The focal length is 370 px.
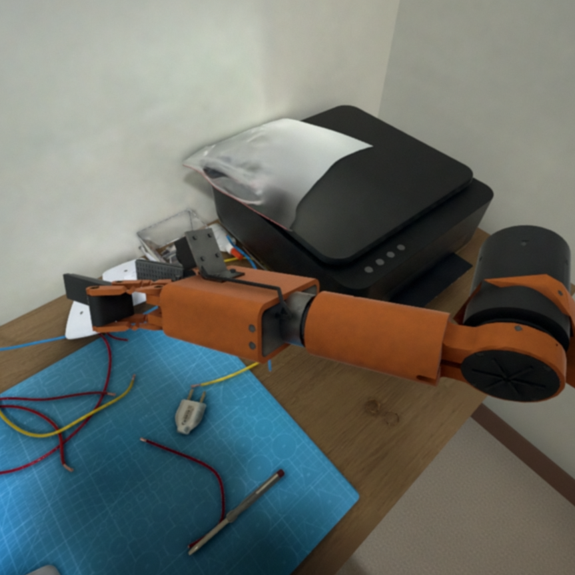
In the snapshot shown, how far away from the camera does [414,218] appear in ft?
1.938

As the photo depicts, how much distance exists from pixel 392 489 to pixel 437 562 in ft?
2.627

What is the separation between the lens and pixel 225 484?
1.576 ft

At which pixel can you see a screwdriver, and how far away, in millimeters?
[258,491], 465 millimeters

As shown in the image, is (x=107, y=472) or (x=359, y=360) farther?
(x=107, y=472)

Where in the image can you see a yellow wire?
(9, 422)

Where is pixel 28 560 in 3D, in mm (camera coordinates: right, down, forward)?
(-292, 310, 434)

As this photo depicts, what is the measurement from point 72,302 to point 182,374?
10.00 inches

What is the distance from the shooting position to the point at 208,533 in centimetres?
44.3

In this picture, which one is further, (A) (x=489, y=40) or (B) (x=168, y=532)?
(A) (x=489, y=40)

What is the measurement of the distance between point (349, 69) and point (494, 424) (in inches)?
45.24

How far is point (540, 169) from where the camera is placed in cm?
73.1

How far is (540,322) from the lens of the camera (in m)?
0.187

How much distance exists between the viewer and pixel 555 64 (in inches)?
24.93

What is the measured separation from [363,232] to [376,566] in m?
0.986

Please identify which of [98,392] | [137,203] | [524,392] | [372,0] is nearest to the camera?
[524,392]

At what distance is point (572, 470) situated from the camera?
1.047 meters

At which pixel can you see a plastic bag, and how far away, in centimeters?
(286,146), 68.9 centimeters

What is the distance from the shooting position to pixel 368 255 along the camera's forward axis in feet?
1.808

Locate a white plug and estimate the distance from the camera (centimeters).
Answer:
(186, 418), 52.2 centimeters

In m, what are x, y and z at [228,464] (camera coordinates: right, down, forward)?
(-0.078, 0.236, 0.496)
